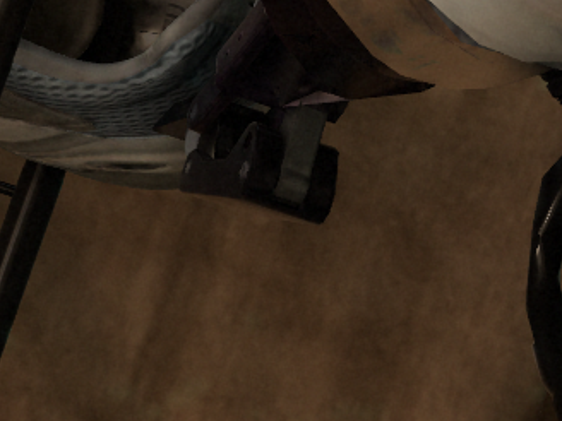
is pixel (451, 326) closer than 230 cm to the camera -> yes
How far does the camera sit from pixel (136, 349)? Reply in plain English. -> Along the camera's viewing axis, pixel (136, 349) is 115.8 cm out.
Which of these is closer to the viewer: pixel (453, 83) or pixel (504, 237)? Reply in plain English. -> Out of pixel (453, 83) and pixel (504, 237), closest to the camera is pixel (453, 83).
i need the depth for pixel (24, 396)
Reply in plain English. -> Measured from the camera, pixel (24, 396) is 113.5 cm away.
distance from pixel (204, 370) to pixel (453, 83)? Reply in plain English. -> The segment joining pixel (204, 370) and pixel (453, 83) has a length of 36.6 cm.
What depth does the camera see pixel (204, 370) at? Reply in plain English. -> The picture puts pixel (204, 370) at a depth of 115.7 cm.
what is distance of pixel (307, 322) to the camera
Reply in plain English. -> Measured from the camera, pixel (307, 322) is 116.1 cm away.
